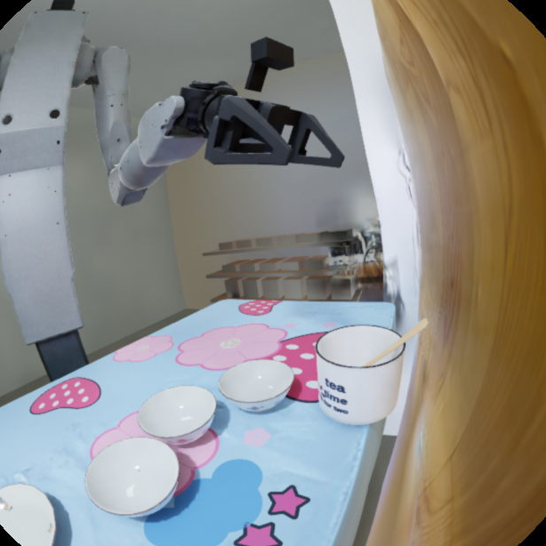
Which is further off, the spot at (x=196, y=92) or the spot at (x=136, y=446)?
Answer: The spot at (x=196, y=92) sits farther back.
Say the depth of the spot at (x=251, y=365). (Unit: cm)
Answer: I'd estimate 31.9 centimetres.
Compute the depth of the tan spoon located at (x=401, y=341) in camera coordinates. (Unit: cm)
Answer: That's 22.5 centimetres.
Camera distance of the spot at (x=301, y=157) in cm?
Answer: The depth is 27.8 centimetres.
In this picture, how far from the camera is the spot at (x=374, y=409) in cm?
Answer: The spot at (x=374, y=409) sits about 21.0 centimetres away.
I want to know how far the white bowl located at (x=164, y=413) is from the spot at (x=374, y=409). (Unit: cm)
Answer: Close to 23.3 centimetres.
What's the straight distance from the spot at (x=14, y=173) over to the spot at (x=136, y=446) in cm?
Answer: I get 60.5 centimetres.
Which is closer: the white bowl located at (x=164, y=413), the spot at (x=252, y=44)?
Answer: I'd say the spot at (x=252, y=44).
